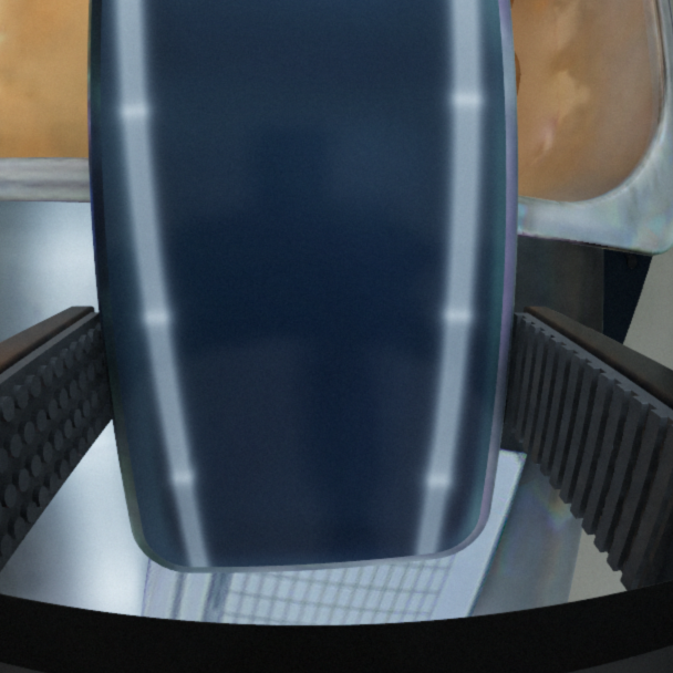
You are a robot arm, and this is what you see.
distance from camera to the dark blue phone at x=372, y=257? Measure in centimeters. It's about 8.9 centimeters away.
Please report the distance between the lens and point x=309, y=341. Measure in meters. Maybe 0.092 meters.
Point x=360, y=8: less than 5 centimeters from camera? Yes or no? No
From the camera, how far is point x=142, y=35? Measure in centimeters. The depth is 7.5 centimeters.
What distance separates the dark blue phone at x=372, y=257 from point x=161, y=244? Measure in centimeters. My estimate is 3.5 centimeters.
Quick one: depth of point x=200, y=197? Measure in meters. 0.084 meters.
